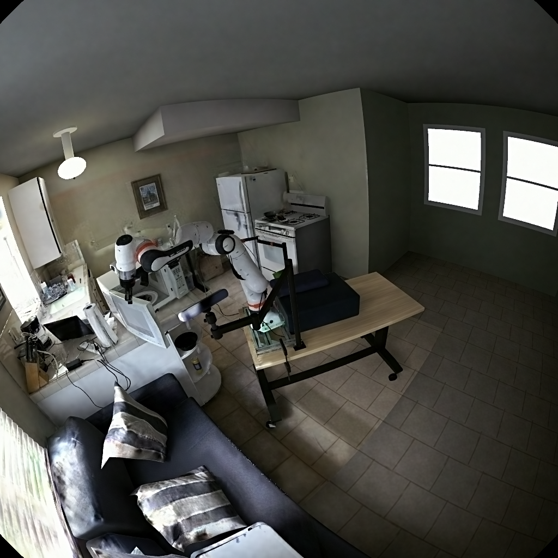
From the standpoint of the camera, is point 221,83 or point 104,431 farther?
point 221,83

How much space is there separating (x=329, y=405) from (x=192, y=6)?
2.467 m

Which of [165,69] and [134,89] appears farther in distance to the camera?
[134,89]

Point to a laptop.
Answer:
[60, 327]

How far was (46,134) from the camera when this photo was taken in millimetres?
1219

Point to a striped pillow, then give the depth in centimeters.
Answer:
(128, 436), 97.3 centimeters

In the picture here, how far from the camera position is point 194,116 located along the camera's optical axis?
6.826 feet

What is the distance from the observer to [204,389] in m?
2.053

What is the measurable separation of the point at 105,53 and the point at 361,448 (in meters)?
2.639

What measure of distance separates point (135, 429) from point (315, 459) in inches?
45.73

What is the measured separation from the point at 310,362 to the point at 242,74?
97.10 inches

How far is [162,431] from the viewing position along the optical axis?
48.37 inches

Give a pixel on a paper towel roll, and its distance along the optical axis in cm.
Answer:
[91, 312], 122.2 cm

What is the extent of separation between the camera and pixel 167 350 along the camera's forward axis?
1.589 m

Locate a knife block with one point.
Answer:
[36, 377]

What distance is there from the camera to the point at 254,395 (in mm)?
2037

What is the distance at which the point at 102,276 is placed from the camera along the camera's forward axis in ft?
5.047

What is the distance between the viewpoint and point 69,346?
4.456 feet

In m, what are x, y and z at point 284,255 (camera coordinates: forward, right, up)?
(2.021, 0.040, 0.180)

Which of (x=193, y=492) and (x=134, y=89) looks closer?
(x=193, y=492)

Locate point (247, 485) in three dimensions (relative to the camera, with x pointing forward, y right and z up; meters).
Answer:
(1.004, -0.158, -1.028)
